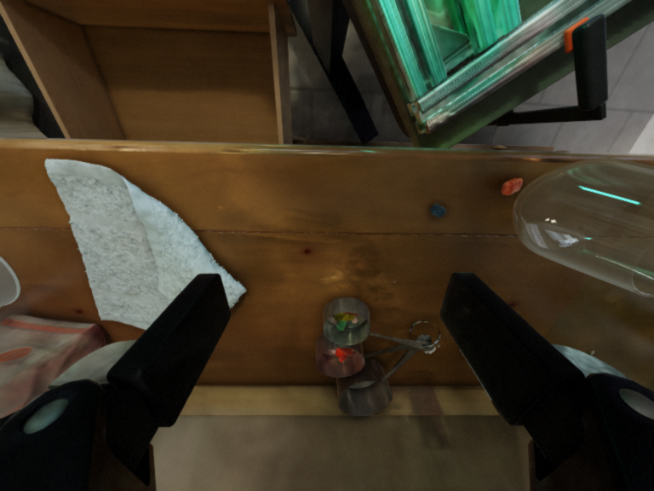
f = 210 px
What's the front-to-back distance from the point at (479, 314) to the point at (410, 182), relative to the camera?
15.1cm.
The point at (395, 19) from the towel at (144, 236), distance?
33.7cm.
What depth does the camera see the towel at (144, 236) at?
23.3cm.
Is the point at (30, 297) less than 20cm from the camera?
No.
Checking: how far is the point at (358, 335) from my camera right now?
29.1cm.
